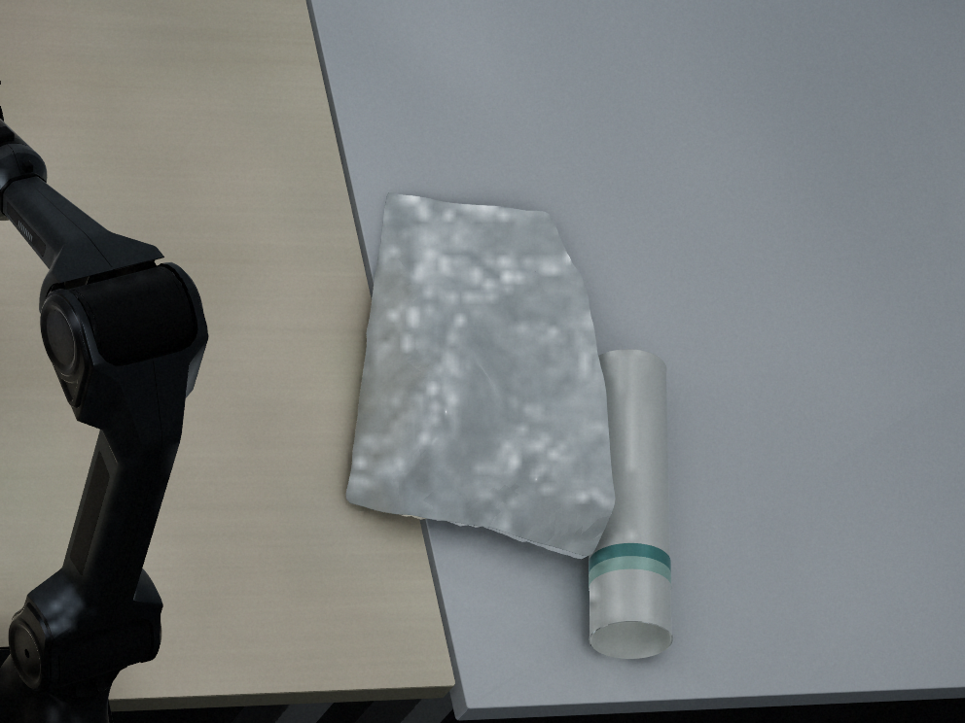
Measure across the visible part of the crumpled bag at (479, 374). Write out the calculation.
True size ≈ 20.1 cm
Edges: (364, 360), (605, 390)
Size in the image = sqrt((605 - 364)^2 + (390 - 360)^2) = 243 px
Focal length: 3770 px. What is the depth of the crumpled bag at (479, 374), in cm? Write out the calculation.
Distance from the camera = focal length * true size / size in the image = 3770 * 20.1 / 243 = 311.8 cm
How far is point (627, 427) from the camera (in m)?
3.130
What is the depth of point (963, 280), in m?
3.451
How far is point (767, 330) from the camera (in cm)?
332.6
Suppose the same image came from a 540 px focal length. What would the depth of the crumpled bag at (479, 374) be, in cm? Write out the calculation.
Distance from the camera = focal length * true size / size in the image = 540 * 20.1 / 243 = 44.7 cm
